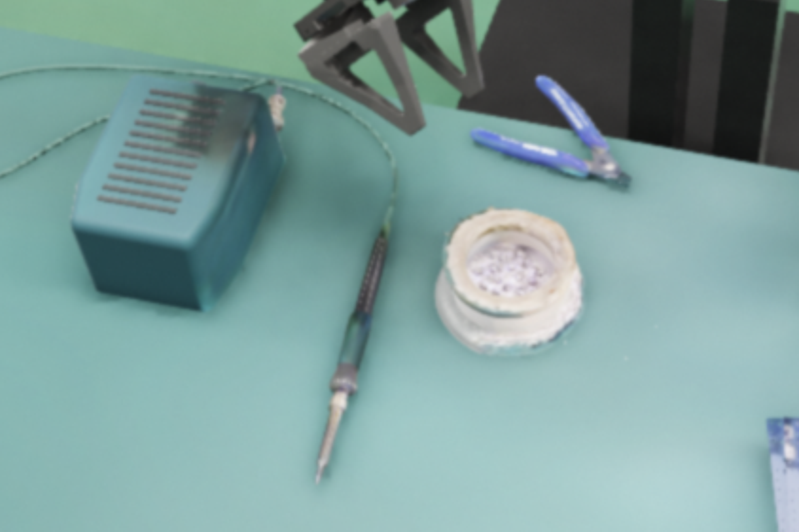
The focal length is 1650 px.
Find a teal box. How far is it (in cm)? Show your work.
Position in the image: (192, 195)
Endpoints: (129, 299), (216, 87)
Size in pixels = sqrt((216 - 129)^2 + (299 - 87)^2) = 229 px
True size ≈ 17.9 cm
Distance = focal length * true size / size in pixels = 1650 * 17.9 / 229 = 129.0 cm
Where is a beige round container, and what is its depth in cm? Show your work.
Position in the image: (481, 243)
Endpoints: (443, 269), (575, 269)
Size in pixels = 575 - 443 = 132 px
True size ≈ 9.8 cm
Distance = focal length * true size / size in pixels = 1650 * 9.8 / 132 = 122.5 cm
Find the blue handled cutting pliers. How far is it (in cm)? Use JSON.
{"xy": [504, 144], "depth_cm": 134.9}
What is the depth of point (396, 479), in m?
1.177
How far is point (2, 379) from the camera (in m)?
1.259
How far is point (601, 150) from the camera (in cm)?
133.8
